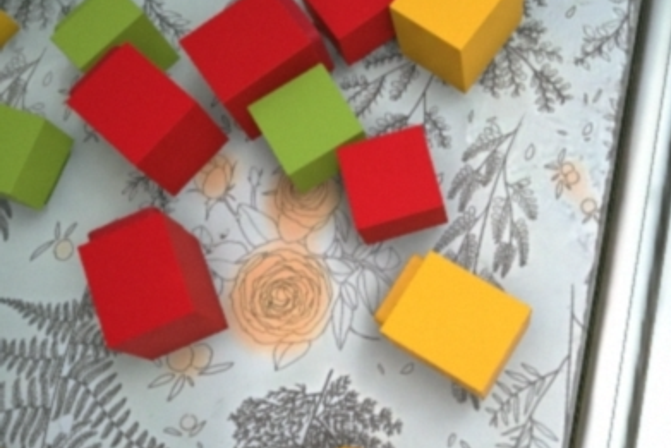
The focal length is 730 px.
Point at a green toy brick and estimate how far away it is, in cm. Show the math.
Pixel: (308, 139)
Endpoints: (284, 84), (337, 173)
Span in pixels = sqrt((337 - 284)**2 + (173 - 84)**2) = 104 px
Actual span ~ 3.6 cm
Depth = focal length * actual span / span in pixels = 730 * 3.6 / 104 = 25.3 cm
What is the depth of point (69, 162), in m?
0.295
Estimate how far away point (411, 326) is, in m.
0.235
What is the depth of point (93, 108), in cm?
26.3
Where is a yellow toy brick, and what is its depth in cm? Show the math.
Pixel: (491, 321)
Endpoints: (393, 285), (511, 356)
Span in pixels = sqrt((511 - 393)**2 + (356 - 285)**2) = 138 px
Actual span ~ 4.5 cm
Depth = focal length * actual span / span in pixels = 730 * 4.5 / 138 = 23.8 cm
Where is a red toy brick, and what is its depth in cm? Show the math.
Pixel: (150, 270)
Endpoints: (126, 216), (173, 351)
Span in pixels = sqrt((173 - 126)**2 + (351 - 216)**2) = 143 px
Actual span ~ 5.1 cm
Depth = focal length * actual span / span in pixels = 730 * 5.1 / 143 = 26.0 cm
